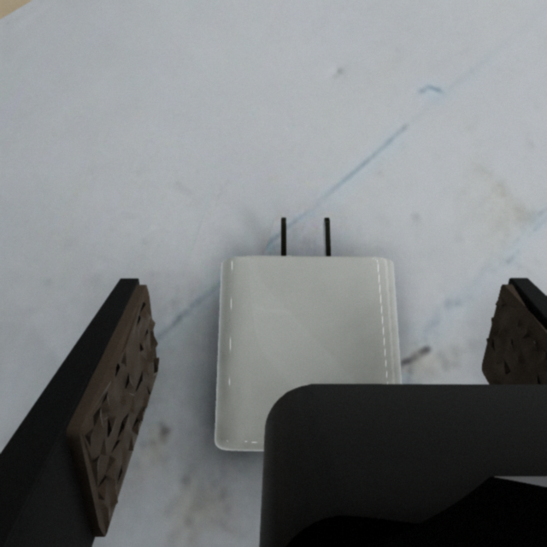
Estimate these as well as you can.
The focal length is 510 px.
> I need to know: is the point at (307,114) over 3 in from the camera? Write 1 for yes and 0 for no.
1
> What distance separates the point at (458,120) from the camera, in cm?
About 17.7 cm
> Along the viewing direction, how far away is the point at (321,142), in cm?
About 17.4 cm
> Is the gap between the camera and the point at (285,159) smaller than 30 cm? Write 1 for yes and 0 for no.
1
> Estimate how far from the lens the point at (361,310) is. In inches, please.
About 5.0 in
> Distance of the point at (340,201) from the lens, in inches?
About 6.6 in
